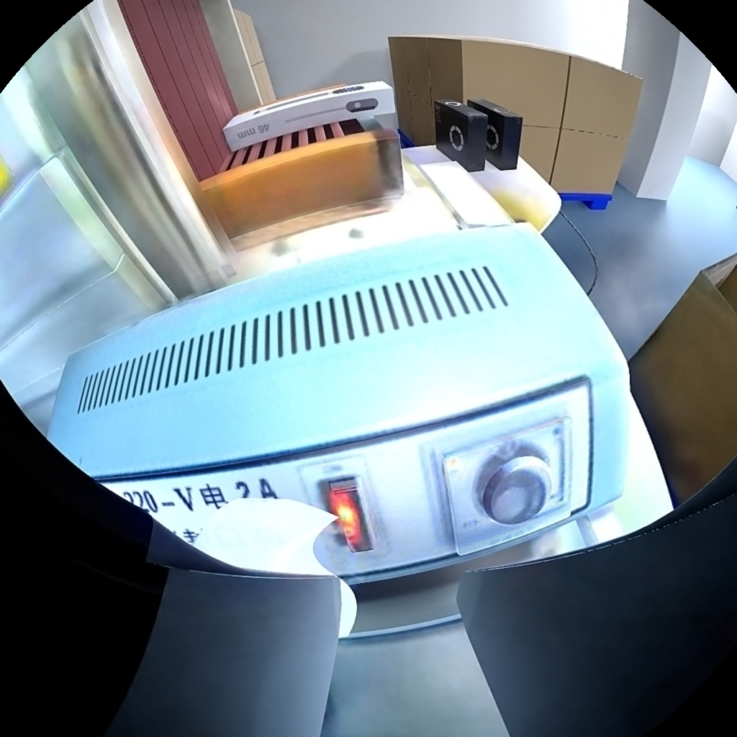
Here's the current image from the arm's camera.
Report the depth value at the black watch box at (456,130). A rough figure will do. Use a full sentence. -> The camera sees the black watch box at (456,130) at a depth of 19 inches.
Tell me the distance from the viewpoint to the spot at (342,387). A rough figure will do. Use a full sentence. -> Looking through the camera, the spot at (342,387) is about 5 inches away.
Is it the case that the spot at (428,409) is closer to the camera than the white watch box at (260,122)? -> Yes.
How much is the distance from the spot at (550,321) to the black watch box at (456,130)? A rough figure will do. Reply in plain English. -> Straight-line distance, the spot at (550,321) to the black watch box at (456,130): 24 inches.
